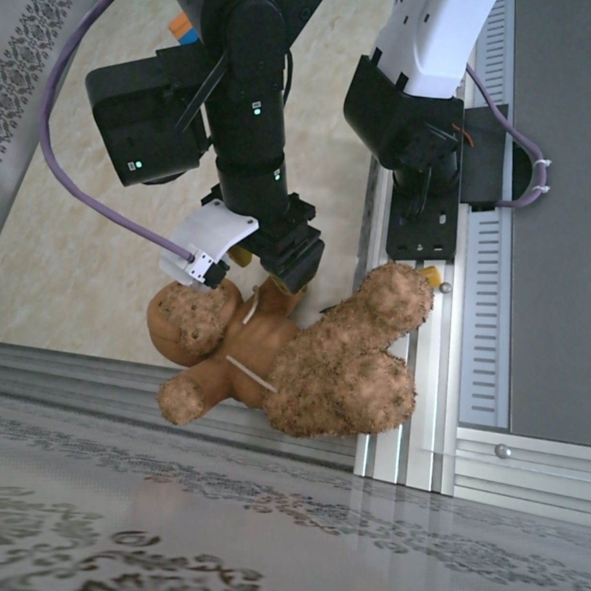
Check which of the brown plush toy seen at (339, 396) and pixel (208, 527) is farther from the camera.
I think the brown plush toy seen at (339, 396).

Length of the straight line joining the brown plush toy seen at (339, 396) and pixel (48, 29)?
Somewhere around 1.034 meters.

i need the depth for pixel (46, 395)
0.659 meters or so.

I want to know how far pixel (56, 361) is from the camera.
Maybe 0.634 meters.

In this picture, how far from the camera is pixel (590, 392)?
Looks like 0.343 meters.

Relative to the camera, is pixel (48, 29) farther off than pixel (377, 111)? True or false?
true

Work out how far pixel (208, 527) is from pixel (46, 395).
Roughly 0.640 meters in a straight line.

